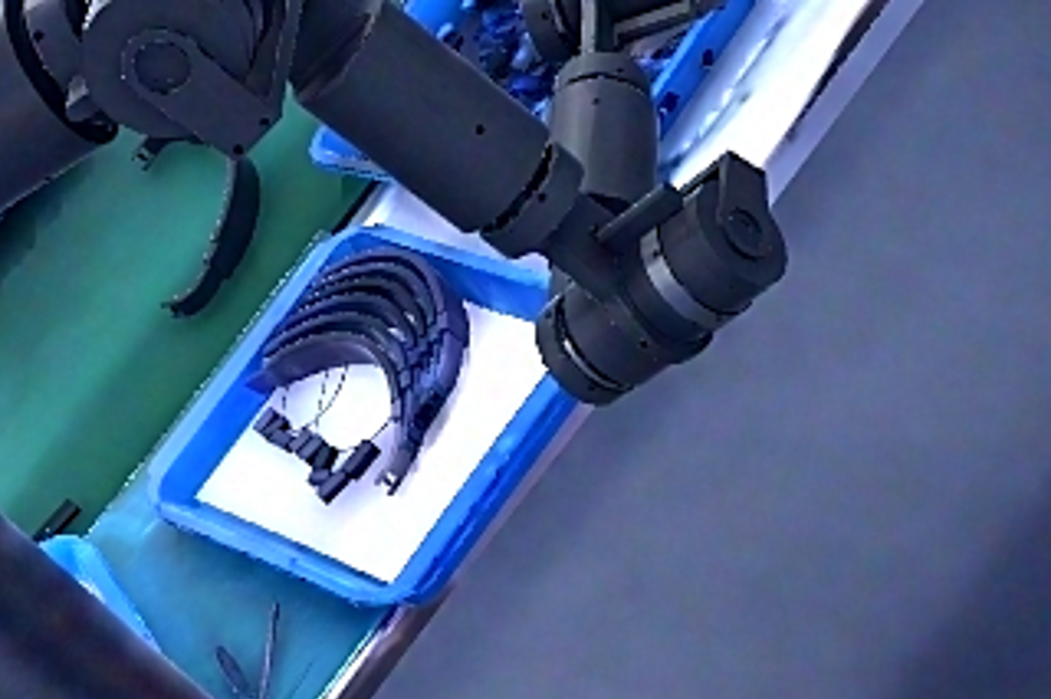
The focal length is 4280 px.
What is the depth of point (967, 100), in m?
4.239
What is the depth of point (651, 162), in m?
2.419
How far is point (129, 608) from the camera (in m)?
3.150
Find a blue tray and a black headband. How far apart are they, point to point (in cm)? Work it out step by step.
Blue tray: pixel (231, 500), depth ≈ 319.8 cm
Black headband: pixel (241, 208), depth ≈ 339.9 cm
Difference in the image plane ≈ 24.6 cm
Depth difference = 339.9 − 319.8 = 20.1 cm
Straight-line distance = √(difference in the image plane² + depth difference²) = √(24.6² + 20.1²) = 31.8 cm
